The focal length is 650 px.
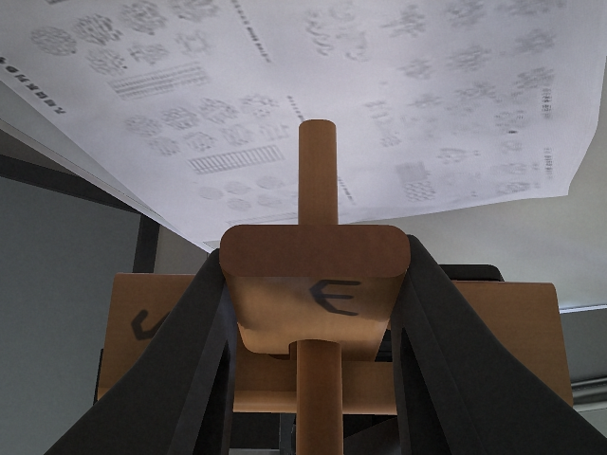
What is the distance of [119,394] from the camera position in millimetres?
72

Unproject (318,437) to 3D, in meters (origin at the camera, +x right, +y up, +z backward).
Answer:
(0.003, -0.037, -0.114)

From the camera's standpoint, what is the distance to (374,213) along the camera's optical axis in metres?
0.457

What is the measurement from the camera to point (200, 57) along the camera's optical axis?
1.028 feet

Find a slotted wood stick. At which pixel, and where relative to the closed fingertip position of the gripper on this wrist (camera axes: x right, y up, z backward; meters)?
[319,363], offset (0.001, -0.018, -0.008)

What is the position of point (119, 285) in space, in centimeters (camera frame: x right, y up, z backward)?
(-3.8, -1.2, -13.4)

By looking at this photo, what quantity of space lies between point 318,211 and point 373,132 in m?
0.242

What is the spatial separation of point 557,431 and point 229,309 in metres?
0.056

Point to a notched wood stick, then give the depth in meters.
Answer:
(285, 270), 0.094 meters

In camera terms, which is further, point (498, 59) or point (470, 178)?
point (470, 178)

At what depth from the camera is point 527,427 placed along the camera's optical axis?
6.3 cm

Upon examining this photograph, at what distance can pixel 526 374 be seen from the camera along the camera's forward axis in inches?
2.77

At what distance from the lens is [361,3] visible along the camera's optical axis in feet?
0.917

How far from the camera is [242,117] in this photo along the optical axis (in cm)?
35.7

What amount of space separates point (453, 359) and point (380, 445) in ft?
0.254

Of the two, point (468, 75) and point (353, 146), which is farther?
point (353, 146)

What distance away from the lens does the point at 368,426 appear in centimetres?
19.7

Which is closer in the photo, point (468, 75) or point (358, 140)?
point (468, 75)

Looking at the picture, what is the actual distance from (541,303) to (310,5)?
7.47 inches
